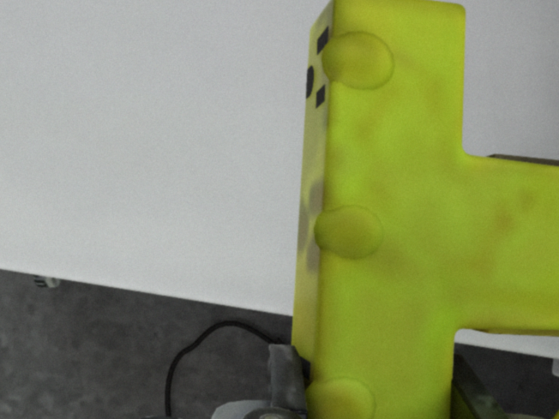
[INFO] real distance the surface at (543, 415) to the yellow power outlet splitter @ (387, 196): 1042 mm
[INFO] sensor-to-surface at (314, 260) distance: 152 mm
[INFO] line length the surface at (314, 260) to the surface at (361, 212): 16 mm
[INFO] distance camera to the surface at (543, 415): 1062 mm
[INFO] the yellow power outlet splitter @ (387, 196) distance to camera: 150 mm
